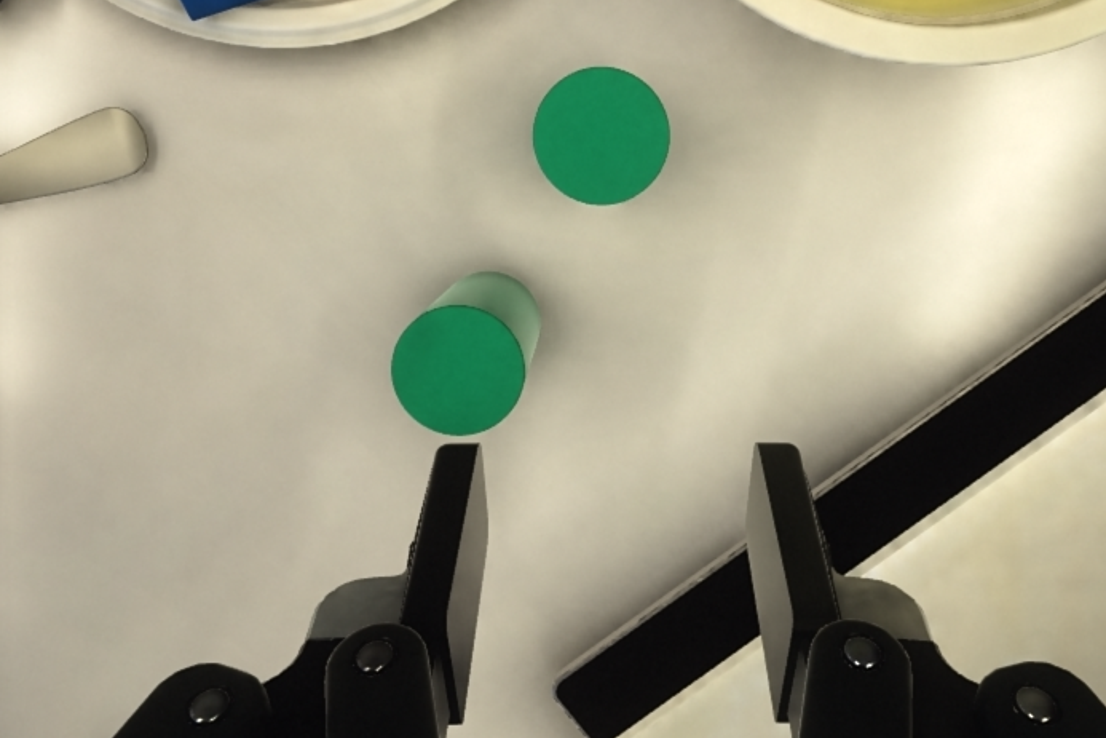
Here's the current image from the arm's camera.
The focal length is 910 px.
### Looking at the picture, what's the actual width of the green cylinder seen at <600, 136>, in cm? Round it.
about 3 cm

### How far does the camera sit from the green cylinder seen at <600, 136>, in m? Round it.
about 0.19 m

